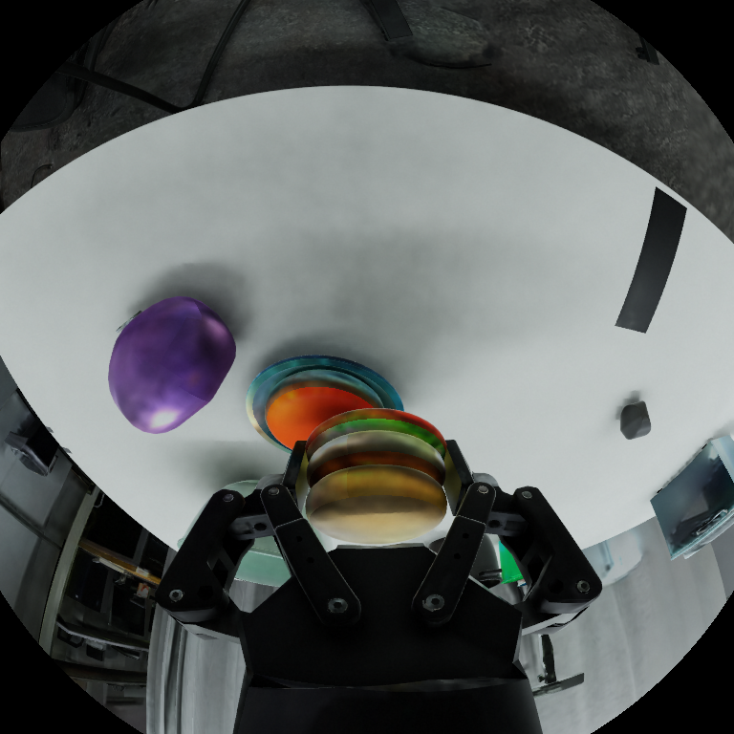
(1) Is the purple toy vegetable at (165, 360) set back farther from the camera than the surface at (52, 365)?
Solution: no
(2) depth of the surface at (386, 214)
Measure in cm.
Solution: ~12.3cm
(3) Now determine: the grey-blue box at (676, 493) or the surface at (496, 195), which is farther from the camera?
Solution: the grey-blue box at (676, 493)
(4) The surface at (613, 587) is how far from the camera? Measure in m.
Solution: ~0.610m
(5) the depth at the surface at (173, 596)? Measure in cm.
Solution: ~5.5cm
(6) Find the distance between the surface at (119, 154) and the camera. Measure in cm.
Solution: ~8.6cm
